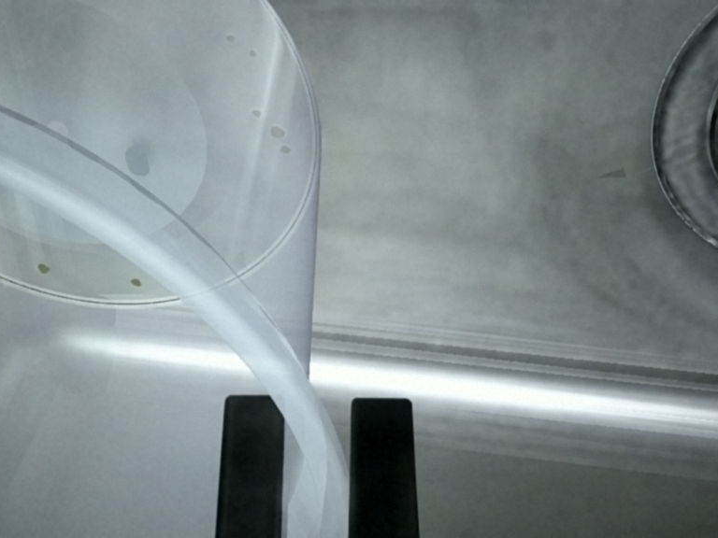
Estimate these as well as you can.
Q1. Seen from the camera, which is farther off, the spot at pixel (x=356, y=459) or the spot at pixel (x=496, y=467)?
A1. The spot at pixel (x=496, y=467).

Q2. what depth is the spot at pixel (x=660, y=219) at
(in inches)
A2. 12.5 inches.

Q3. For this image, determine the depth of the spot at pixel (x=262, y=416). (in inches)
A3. 4.8 inches.

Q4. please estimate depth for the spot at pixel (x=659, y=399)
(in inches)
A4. 13.9 inches.

